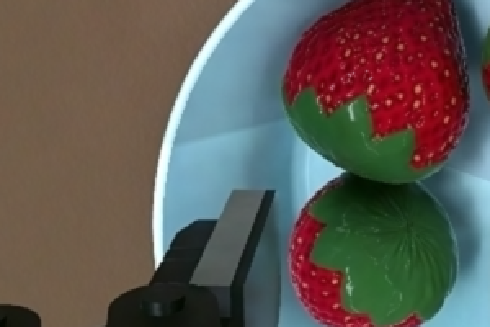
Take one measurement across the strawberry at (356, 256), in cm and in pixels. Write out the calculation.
Actual size: about 3.2 cm
Endpoints: (289, 247), (458, 271)
Apparent size = sqrt((458 - 289)^2 + (271 - 247)^2) = 171 px
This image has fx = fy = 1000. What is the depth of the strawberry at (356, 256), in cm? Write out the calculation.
Distance from the camera = focal length * actual size / apparent size = 1000 * 3.2 / 171 = 18.7 cm
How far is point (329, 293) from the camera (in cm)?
18.2
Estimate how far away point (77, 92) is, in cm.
23.2
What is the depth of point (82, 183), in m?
0.23
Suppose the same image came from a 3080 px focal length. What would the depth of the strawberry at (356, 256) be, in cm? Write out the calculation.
Distance from the camera = focal length * actual size / apparent size = 3080 * 3.2 / 171 = 57.6 cm
